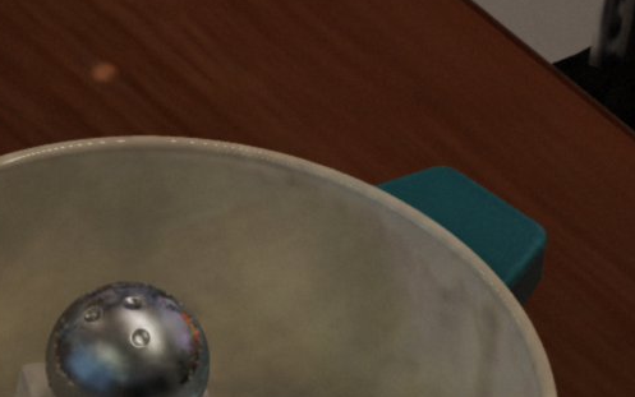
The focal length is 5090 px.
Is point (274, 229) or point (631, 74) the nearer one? point (274, 229)
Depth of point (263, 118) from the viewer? 96.6 centimetres
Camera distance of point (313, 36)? 98.6 centimetres
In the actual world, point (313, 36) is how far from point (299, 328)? 11.9 centimetres
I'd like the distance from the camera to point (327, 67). 97.9 centimetres
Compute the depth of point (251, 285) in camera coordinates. 87.7 centimetres
